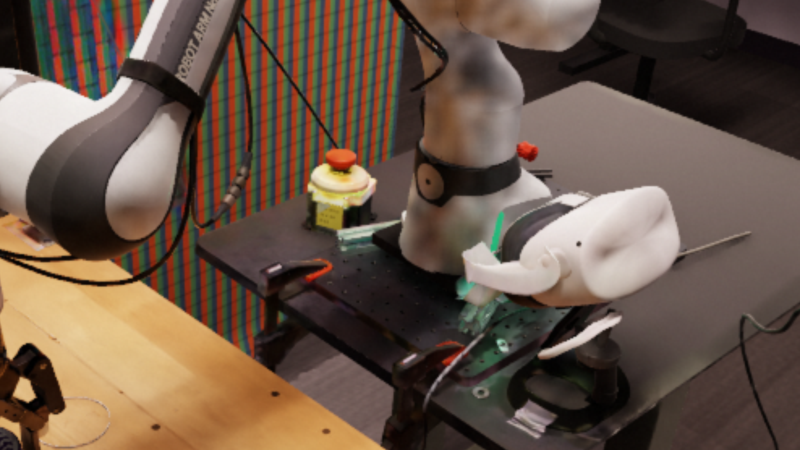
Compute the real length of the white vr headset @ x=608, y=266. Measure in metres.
Roughly 0.226 m.
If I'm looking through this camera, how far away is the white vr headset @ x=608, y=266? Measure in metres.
Roughly 1.046 m.
